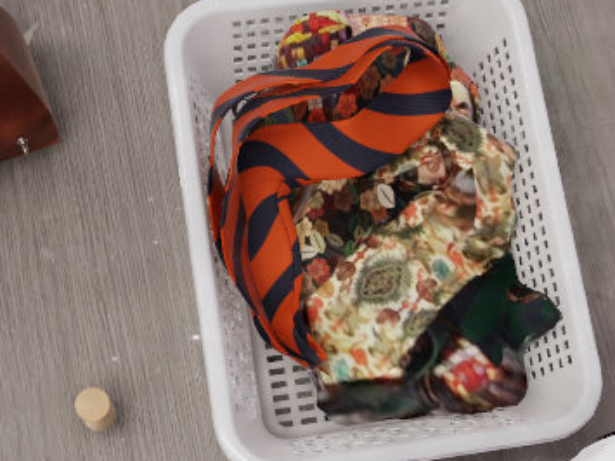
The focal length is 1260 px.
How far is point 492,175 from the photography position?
92.1cm

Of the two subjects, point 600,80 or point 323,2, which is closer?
point 323,2

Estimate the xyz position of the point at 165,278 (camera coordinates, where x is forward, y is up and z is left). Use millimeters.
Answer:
(968, -36, 108)

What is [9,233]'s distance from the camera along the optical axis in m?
0.970

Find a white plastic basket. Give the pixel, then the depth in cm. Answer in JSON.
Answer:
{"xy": [200, 38], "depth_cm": 93.0}

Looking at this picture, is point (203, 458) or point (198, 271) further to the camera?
point (203, 458)

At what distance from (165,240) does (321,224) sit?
0.137m

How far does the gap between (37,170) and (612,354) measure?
46.8 cm

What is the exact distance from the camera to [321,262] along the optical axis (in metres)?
0.909

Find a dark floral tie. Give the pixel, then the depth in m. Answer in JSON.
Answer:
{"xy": [352, 208], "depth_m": 0.924}

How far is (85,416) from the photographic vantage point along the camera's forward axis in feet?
2.900

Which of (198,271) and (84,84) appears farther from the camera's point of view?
(84,84)

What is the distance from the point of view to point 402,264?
35.95 inches

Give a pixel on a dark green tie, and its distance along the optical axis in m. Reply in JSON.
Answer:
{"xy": [501, 302], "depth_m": 0.931}

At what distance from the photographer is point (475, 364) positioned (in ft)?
2.939

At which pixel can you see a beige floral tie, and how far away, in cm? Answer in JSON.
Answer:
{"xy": [451, 215], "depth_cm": 92.5}

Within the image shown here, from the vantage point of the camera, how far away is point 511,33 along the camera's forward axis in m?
0.931

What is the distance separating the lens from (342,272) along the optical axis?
90.9 cm

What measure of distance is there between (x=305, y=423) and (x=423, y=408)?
0.293 feet

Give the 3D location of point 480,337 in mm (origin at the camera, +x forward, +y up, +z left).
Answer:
(910, -77, -125)

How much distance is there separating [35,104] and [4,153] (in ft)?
0.219
